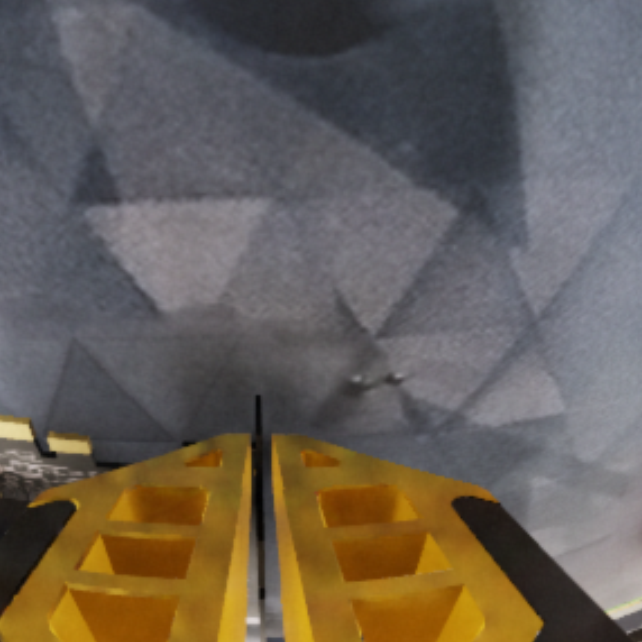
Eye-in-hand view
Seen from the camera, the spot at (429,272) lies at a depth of 88 millimeters.
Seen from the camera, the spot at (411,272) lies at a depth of 87 millimeters.
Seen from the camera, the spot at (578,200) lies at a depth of 83 millimeters.
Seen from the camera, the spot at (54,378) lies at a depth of 95 millimeters.
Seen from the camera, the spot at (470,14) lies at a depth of 63 millimeters.
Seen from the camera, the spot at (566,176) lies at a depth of 80 millimeters.
